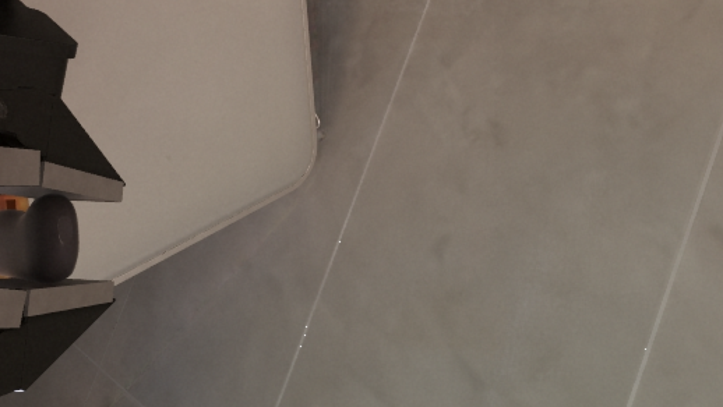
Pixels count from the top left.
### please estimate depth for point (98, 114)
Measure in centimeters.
About 51.2 cm

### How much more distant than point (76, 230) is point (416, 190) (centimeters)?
About 59.3 cm

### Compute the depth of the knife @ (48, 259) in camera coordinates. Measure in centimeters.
About 12.8 cm

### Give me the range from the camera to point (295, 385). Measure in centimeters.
About 75.7 cm

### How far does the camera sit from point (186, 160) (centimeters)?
About 60.8 cm

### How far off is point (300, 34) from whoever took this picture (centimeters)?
About 69.1 cm

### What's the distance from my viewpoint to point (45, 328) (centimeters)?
About 12.4 cm

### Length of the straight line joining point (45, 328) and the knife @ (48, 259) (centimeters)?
About 1.6 cm

